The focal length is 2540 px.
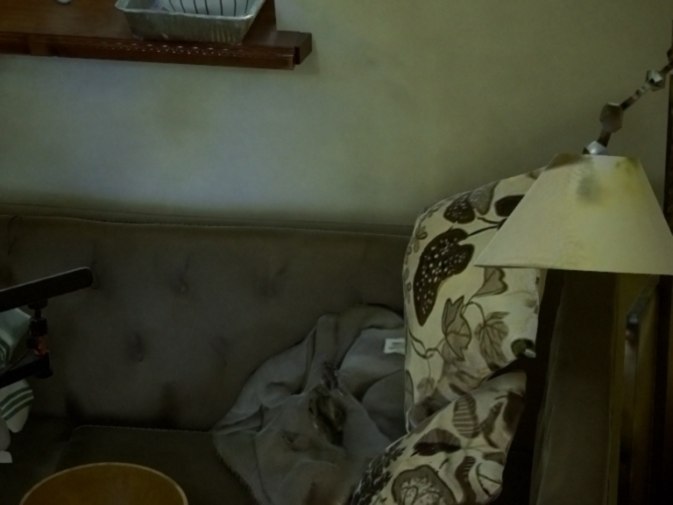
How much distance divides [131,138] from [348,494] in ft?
2.60

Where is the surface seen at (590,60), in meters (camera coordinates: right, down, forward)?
(0.434, -0.327, 4.335)

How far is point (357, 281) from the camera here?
14.536ft

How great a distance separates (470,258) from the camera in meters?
4.12

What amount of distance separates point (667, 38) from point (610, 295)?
44.5 cm

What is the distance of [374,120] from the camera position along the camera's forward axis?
4.46m

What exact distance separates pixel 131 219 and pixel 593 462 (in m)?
1.10

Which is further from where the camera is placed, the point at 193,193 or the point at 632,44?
the point at 193,193

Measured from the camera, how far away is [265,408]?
14.592 feet

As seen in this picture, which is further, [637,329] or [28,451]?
[28,451]

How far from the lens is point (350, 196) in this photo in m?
4.54

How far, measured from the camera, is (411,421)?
4196 mm

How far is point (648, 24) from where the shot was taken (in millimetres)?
4284

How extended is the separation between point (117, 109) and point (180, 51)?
0.23 metres

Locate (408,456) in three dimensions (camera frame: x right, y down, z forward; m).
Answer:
(0.115, 0.325, 4.046)

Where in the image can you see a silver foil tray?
(197, 25)

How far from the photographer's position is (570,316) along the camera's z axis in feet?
13.90

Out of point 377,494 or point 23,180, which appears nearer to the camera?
point 377,494
